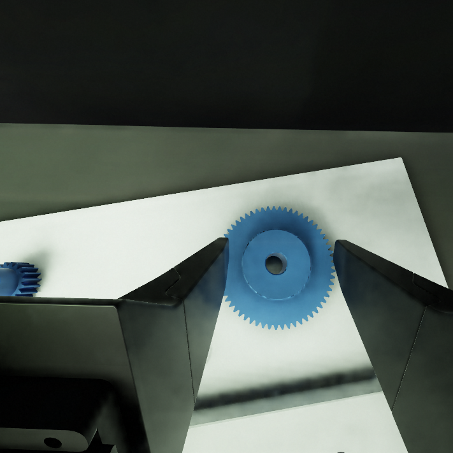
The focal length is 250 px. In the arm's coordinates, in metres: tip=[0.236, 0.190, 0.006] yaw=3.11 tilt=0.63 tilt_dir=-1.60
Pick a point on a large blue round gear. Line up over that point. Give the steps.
Large blue round gear: at (244, 284)
Spot straight below the gripper: (278, 252)
Error right in the picture: about -0.017 m
Error up in the picture: about -0.016 m
Picture right, in the arm's axes = (cos(yaw), sin(yaw)) = (cos(3.11), sin(3.11)) = (-1.000, 0.032)
Picture up, in the arm's axes = (-sin(yaw), cos(yaw)) = (-0.032, -1.000)
Move = error right * picture right + error up * picture up = -0.017 * (-1.000, 0.032) + (-0.016) * (-0.032, -1.000) = (0.018, 0.015) m
Goal = tip + move = (0.236, 0.190) + (0.018, 0.015) = (0.254, 0.205) m
Length of the move = sqrt(0.018^2 + 0.015^2) = 0.023 m
Already lined up (within 0.02 m)? 0.023 >= 0.02, so no
